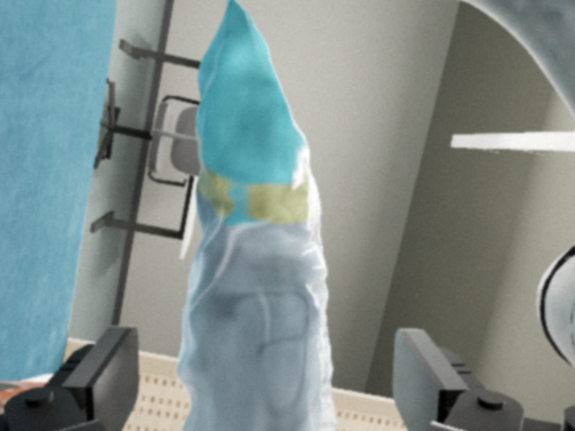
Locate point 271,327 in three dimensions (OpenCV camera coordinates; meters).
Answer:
(-0.004, 0.029, 0.136)

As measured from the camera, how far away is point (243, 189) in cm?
13.3

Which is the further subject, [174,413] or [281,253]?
[174,413]

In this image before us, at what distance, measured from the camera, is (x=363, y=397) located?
1011mm

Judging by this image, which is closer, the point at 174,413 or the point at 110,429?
the point at 110,429

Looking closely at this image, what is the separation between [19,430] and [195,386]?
5.8 cm

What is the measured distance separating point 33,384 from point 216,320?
0.472 meters

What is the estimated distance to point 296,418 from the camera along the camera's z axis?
0.451 feet

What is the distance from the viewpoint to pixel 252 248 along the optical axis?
0.134 metres

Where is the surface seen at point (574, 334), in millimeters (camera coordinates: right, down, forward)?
(182, 75, 340)

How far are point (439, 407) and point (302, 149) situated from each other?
0.233 ft

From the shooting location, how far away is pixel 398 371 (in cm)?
14.5

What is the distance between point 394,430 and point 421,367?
3.281ft

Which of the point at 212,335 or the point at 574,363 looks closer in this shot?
the point at 212,335

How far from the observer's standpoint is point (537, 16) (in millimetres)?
329

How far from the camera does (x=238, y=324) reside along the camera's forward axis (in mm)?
136

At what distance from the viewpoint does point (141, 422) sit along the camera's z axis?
984 millimetres

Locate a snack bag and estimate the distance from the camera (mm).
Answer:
(234,302), 136 mm
